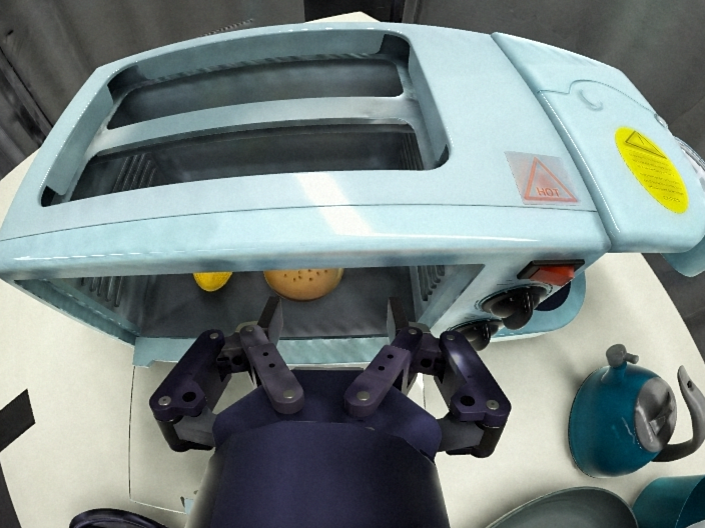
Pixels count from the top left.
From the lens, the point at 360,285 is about 27 centimetres away.
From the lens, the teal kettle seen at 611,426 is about 21 centimetres away.
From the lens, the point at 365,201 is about 11 centimetres away.
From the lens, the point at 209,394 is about 13 centimetres away.
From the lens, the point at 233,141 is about 27 centimetres away.
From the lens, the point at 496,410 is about 10 centimetres away.
